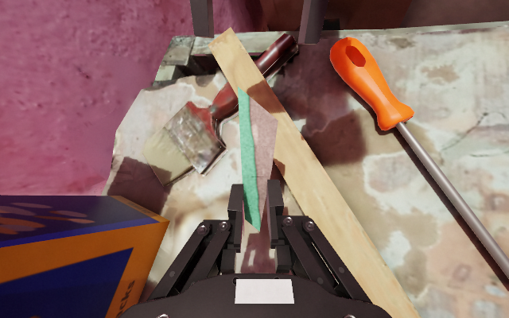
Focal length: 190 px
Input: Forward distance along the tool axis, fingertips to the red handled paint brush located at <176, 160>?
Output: 0.102 m from the fingertips.
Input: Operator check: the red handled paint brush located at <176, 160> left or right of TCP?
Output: Left!
